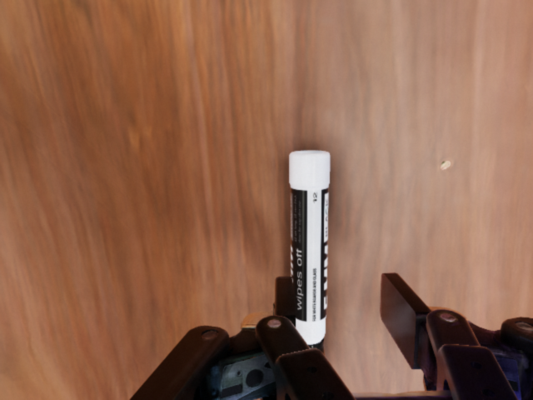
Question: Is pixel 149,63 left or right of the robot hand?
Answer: I'm going with left.

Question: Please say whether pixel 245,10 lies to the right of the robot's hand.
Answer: Nope

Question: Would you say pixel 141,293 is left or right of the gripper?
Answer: I'm going with left.

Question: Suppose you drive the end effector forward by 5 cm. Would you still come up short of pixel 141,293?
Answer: Nope

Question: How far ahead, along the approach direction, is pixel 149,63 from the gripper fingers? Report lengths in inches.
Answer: Looks like 0.8 in.

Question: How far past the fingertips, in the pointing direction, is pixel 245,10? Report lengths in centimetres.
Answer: 2.2 cm forward.

